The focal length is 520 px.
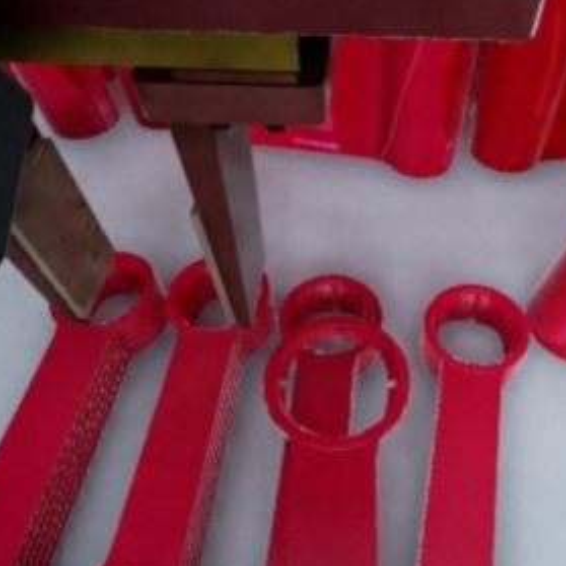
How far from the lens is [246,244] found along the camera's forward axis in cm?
11.8

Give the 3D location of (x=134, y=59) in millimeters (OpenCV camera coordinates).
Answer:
(-18, -29, 71)

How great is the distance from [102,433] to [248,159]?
0.130 m

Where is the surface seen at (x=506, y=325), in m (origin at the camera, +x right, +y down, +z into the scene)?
(0.091, 0.017, 0.193)

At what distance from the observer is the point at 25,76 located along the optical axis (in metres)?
0.282

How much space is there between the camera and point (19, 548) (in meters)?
0.161

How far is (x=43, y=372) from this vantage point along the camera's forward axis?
0.195 metres

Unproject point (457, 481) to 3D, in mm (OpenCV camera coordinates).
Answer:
(56, 61, 152)

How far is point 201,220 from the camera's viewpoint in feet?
0.335

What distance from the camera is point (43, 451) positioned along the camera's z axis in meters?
0.176

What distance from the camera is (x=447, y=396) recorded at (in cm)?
16.9

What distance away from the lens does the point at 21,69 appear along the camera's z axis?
11.02 inches

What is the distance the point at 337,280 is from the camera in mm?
205
